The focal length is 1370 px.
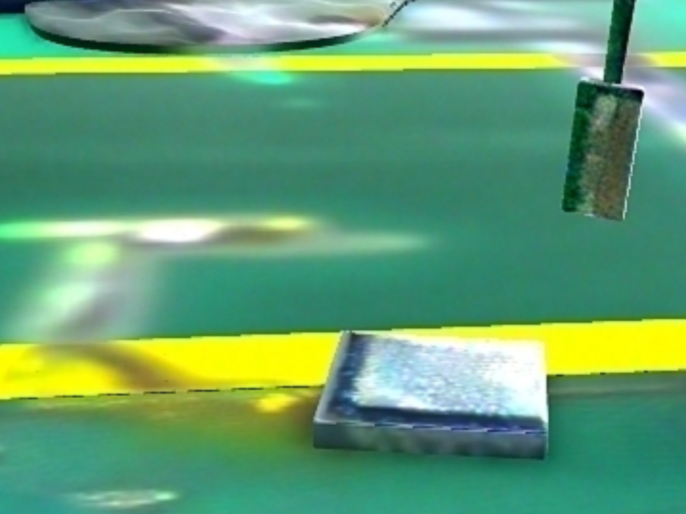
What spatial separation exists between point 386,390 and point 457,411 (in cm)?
2.1

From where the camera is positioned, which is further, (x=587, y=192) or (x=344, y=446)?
(x=587, y=192)

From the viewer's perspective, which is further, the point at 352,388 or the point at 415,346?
the point at 415,346

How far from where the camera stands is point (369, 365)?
36.8 centimetres

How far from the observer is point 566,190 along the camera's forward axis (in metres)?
0.38

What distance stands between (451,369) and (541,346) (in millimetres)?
31

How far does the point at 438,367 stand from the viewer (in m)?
0.37

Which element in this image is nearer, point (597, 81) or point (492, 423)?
point (492, 423)

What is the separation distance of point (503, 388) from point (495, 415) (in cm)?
1.6

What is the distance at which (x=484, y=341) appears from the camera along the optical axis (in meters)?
0.39

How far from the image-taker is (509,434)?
13.09 inches

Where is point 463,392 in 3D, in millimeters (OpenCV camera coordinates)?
(31, 35, 353)

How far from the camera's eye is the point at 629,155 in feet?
1.20

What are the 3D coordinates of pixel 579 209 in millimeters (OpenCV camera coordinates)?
(66, -13, 380)

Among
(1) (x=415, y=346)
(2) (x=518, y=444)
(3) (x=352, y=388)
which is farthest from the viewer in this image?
(1) (x=415, y=346)

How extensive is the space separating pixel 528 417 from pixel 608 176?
0.07m

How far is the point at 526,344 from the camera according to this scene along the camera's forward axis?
38.3 cm

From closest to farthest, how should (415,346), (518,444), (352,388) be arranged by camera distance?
(518,444)
(352,388)
(415,346)

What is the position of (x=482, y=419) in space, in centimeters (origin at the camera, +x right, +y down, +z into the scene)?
(3.5, 4.0, 33.8)

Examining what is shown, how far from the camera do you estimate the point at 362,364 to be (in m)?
0.37

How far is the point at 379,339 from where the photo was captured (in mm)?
386
